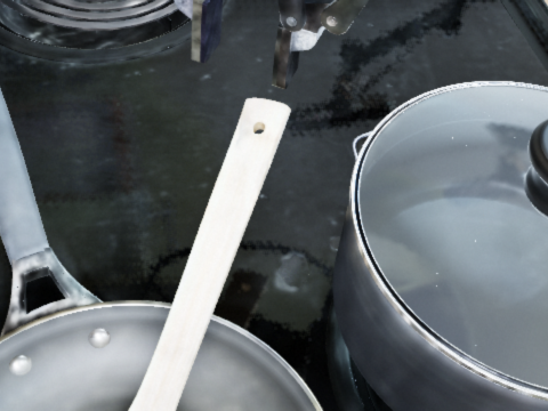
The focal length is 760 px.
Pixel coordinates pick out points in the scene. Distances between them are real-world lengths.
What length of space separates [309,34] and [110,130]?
0.24 meters

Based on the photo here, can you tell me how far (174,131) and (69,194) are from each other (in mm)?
90

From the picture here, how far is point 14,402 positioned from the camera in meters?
0.40

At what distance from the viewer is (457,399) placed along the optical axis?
1.180 ft

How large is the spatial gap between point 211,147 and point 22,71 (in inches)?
6.38

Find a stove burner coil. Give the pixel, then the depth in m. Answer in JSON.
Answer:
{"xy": [148, 10], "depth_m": 0.619}

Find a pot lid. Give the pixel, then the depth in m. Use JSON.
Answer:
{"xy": [481, 264], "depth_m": 0.352}

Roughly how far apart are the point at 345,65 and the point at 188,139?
150mm

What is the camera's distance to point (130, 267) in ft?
1.58

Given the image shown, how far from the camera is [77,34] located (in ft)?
2.19

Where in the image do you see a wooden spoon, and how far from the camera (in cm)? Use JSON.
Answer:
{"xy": [231, 188], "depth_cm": 42.4}

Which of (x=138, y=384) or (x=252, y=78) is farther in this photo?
(x=252, y=78)

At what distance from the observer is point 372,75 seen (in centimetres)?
61.0

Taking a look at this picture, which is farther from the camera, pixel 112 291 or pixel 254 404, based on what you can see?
pixel 112 291

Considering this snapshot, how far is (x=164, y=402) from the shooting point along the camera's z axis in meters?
0.38

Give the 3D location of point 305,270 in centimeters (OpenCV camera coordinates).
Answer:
(2.0, 4.2, 49.2)

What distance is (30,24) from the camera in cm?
66.9

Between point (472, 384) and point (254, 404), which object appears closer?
point (472, 384)

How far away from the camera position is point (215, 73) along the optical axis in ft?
1.96

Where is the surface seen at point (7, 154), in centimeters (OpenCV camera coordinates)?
(-14.9, -2.8, 42.7)
